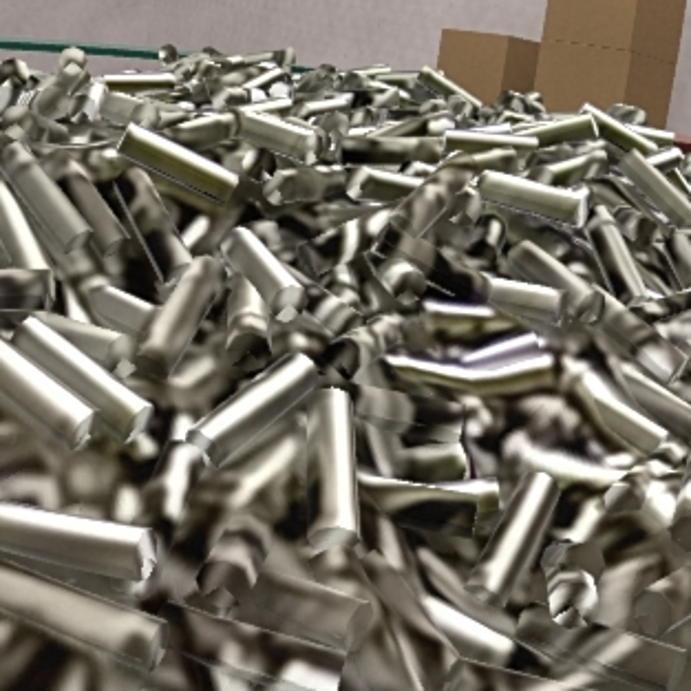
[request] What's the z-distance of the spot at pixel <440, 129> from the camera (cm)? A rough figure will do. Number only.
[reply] 16
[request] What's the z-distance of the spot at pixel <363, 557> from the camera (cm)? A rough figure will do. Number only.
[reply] 8
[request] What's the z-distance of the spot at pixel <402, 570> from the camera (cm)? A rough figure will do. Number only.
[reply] 8
